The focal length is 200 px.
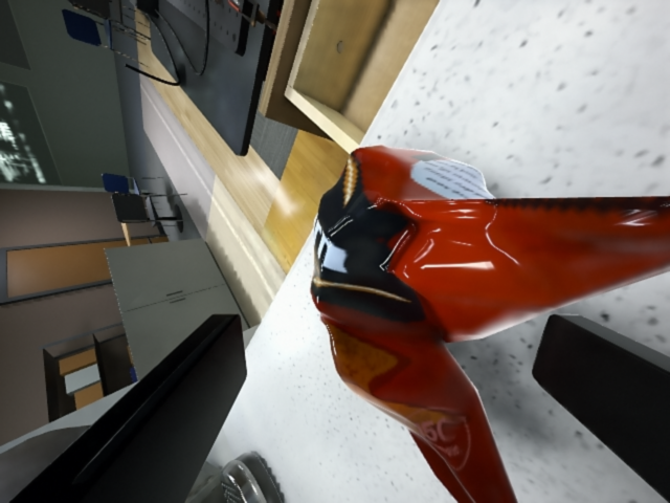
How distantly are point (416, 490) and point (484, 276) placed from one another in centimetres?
19.8

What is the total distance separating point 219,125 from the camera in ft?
1.375

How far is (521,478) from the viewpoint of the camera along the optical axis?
0.099 m

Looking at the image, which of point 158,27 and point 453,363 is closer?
point 453,363

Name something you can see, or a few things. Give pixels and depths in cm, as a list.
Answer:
- red packet (429, 287): 4.8 cm

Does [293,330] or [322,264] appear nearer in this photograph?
[322,264]

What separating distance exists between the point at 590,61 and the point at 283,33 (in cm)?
26.3

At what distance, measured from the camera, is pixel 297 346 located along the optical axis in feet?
0.699

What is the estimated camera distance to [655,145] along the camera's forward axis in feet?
0.199

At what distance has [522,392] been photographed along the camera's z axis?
3.65 inches

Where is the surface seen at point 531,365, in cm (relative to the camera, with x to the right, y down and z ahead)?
(8.7, 5.0, 8.9)

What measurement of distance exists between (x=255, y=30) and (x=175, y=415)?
0.444 meters

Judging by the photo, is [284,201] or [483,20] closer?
[483,20]

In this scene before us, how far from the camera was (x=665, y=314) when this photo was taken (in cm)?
6.5

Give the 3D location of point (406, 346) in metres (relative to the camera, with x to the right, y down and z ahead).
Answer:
(0.029, 0.038, 0.080)

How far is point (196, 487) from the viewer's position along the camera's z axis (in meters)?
0.541

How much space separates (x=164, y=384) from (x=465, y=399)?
94 mm

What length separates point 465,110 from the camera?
89 mm
